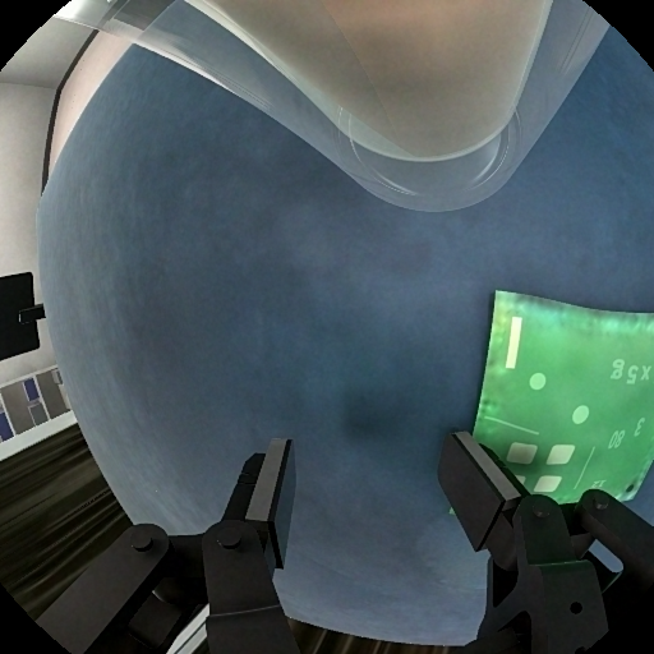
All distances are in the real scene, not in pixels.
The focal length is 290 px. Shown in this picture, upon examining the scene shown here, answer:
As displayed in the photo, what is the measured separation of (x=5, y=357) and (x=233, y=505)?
1650mm

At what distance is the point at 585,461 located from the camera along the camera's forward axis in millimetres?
66

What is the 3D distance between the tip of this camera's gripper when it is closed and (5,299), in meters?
1.59

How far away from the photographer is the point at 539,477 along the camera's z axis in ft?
0.25

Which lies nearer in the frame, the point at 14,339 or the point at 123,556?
the point at 123,556

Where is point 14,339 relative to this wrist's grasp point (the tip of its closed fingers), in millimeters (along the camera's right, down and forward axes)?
(-1497, 12, 682)

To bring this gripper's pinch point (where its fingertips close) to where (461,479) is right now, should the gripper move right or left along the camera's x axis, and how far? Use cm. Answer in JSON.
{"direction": "right", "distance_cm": 2.6}

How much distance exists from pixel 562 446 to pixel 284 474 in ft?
0.31

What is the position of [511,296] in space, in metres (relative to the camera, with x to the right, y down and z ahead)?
(0.055, -0.009, 0.072)

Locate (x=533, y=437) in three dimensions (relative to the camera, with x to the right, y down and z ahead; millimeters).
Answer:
(70, 37, 74)

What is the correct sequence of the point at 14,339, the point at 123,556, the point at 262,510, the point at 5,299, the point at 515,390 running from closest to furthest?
the point at 123,556, the point at 262,510, the point at 515,390, the point at 5,299, the point at 14,339

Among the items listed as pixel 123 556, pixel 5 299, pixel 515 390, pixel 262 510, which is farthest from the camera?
pixel 5 299

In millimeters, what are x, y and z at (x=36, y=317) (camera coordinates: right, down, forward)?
(-1380, -45, 855)

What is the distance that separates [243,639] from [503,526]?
62 mm

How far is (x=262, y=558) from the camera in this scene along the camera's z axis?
0.132ft

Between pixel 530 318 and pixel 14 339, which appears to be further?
pixel 14 339

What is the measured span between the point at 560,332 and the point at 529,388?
0.80 inches

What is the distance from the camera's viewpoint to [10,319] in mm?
733

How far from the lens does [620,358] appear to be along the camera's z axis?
0.188 ft

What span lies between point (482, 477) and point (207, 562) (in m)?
0.07

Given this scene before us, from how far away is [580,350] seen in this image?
0.06 metres

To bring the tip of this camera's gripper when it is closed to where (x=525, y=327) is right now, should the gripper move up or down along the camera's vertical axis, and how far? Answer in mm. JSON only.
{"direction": "up", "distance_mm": 46}

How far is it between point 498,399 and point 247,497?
0.266 ft

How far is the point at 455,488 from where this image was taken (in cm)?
7.5

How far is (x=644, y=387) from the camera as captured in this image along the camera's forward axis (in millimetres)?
53

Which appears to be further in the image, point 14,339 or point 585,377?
point 14,339

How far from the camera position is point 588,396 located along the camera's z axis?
0.209ft
